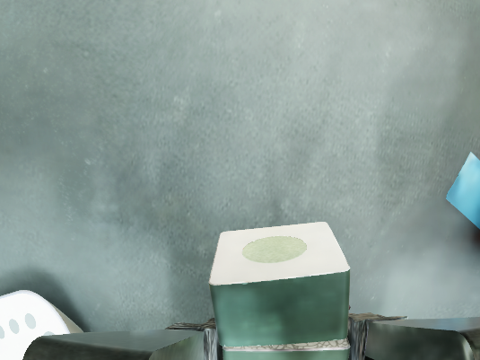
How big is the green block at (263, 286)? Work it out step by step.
True size ≈ 3.6 cm
Edges: (210, 291), (349, 279)
Size in pixels = sqrt((349 - 210)^2 + (291 - 279)^2) = 140 px
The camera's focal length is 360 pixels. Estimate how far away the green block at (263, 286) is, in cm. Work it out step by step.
Depth = focal length * true size / size in pixels = 360 * 3.6 / 140 = 9.3 cm
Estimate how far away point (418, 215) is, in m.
0.163
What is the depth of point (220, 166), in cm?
15.6
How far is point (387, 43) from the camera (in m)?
0.141
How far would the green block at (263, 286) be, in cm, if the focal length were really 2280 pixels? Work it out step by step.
Depth = focal length * true size / size in pixels = 2280 * 3.6 / 140 = 58.6 cm
